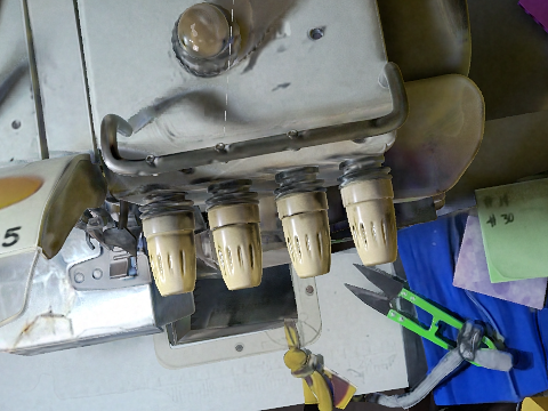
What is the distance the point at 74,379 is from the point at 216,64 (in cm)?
31.0

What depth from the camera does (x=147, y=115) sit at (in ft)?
0.628

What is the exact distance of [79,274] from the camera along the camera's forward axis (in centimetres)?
29.5

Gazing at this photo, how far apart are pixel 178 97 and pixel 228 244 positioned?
62mm

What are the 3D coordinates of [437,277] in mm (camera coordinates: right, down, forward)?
(124, 55, 358)

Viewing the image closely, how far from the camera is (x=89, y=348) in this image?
1.276 ft

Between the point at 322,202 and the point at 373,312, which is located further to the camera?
the point at 373,312

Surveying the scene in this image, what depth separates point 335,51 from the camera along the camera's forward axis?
0.185 metres

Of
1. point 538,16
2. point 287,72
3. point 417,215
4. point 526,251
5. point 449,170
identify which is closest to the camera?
point 287,72

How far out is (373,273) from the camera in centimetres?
36.5

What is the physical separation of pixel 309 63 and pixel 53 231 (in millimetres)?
111

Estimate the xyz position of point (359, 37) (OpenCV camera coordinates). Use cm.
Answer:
(3.3, -6.5, 18.5)

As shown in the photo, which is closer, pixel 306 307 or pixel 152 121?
pixel 152 121

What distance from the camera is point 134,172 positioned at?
0.166m

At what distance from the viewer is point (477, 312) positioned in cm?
35.2

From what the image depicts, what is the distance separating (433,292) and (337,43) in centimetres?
23.7

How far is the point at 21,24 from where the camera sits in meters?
0.202
